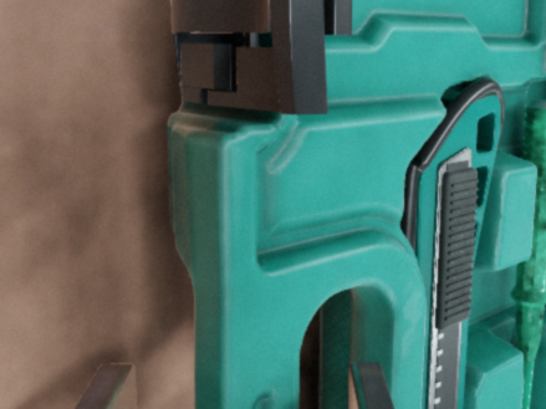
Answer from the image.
**Question:** Is point (356, 292) or point (515, 102) the nearer one?
**Answer:** Point (356, 292).

**Question:** What's the camera's distance to point (128, 81)? Answer in inches.
**Answer:** About 6.2 in.

**Question:** Is point (284, 45) in excess of 9.1 in from the lens?
**Answer:** No.

**Question:** For this image, is point (169, 306) less than 12 in away from the camera?
**Answer:** Yes.

**Question:** Point (172, 342) is how far from the camera? Answer in inches.
**Answer:** About 7.0 in.

**Question:** How far is point (172, 62) from where the picture was taken? Answer in inches.
**Answer:** About 6.4 in.

